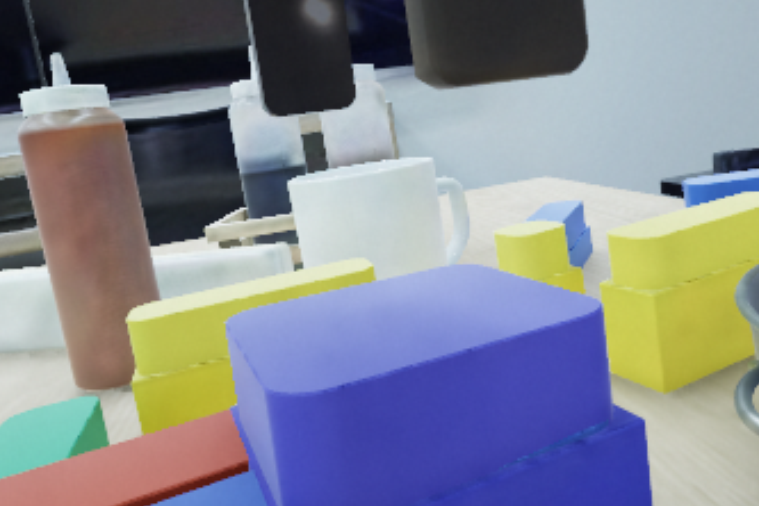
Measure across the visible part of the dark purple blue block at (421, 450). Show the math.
Real span ≈ 5.9 cm
Opposite edges: (264, 495), (612, 396)
Span in the image = √((612 - 264)² + (495 - 396)²) = 362 px
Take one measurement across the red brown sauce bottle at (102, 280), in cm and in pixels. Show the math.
Real span ≈ 14.0 cm
Opposite edges: (66, 109), (124, 384)
Span in the image = √((124 - 66)² + (384 - 109)²) = 281 px
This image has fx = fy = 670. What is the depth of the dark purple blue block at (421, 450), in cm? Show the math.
Depth = focal length · real span / span in the image = 670 · 5.9 / 362 = 10.9 cm
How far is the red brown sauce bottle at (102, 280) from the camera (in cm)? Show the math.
Depth = focal length · real span / span in the image = 670 · 14.0 / 281 = 33.4 cm
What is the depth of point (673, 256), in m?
0.251
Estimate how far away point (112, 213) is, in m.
0.340
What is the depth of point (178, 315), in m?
0.240
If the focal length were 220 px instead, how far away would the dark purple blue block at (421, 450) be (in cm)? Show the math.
Depth = focal length · real span / span in the image = 220 · 5.9 / 362 = 3.6 cm
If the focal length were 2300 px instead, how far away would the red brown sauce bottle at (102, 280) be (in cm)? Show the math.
Depth = focal length · real span / span in the image = 2300 · 14.0 / 281 = 114.6 cm
